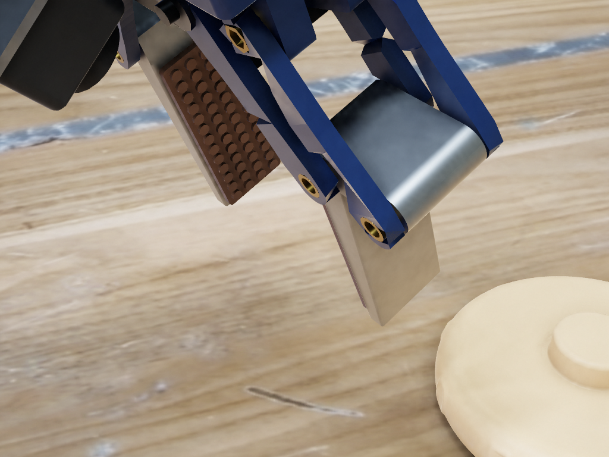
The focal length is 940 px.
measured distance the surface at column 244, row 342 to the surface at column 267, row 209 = 8.1 centimetres
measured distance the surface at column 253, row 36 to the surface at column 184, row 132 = 9.8 centimetres
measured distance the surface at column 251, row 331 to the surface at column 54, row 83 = 17.0 centimetres
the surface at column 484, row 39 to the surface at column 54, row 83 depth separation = 35.8 centimetres
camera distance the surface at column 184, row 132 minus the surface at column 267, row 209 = -13.2 centimetres
